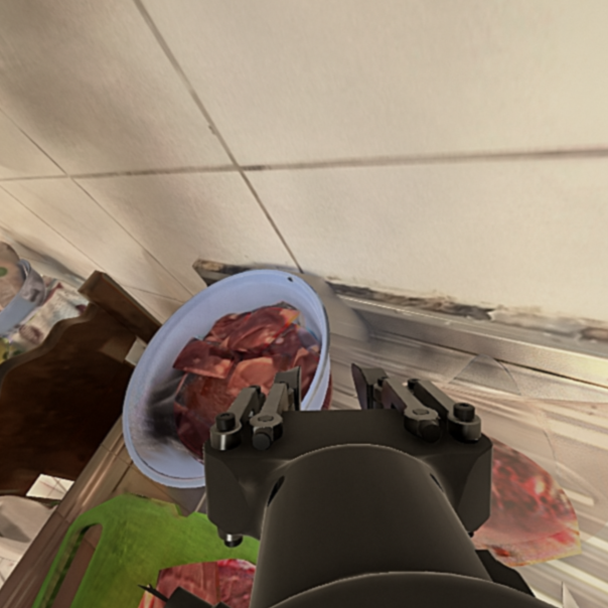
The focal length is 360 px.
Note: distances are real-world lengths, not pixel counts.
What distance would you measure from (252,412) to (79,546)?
41.8cm

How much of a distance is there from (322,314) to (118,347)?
0.411 meters

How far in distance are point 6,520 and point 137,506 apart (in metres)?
0.233

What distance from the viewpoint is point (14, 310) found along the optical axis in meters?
0.952

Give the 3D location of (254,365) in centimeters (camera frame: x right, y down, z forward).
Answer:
(-5.4, 6.8, 39.3)

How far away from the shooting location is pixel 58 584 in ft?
1.272

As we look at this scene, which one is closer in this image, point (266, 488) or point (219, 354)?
point (266, 488)

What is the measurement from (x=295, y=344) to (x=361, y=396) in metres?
0.242

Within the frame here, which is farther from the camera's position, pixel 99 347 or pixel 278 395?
pixel 99 347

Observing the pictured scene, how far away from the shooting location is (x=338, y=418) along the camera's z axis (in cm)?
13.5

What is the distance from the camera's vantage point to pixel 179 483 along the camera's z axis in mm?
306

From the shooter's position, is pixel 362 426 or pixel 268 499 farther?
pixel 362 426

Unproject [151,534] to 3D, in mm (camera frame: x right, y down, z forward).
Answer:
(-159, 241, 379)

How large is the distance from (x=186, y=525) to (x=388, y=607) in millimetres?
406

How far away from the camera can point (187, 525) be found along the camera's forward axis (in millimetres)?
371

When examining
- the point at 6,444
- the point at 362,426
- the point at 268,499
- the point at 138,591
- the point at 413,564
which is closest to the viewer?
the point at 413,564

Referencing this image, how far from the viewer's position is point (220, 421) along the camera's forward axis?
0.375 ft

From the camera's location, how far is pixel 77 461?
591 mm

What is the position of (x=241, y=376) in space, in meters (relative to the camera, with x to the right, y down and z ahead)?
(-0.068, 0.079, 0.390)

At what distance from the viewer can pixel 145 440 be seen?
37.3 centimetres

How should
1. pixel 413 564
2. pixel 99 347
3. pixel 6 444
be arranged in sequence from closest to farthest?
1. pixel 413 564
2. pixel 6 444
3. pixel 99 347

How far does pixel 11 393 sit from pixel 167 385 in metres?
0.207

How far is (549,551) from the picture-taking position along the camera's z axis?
26.4 centimetres
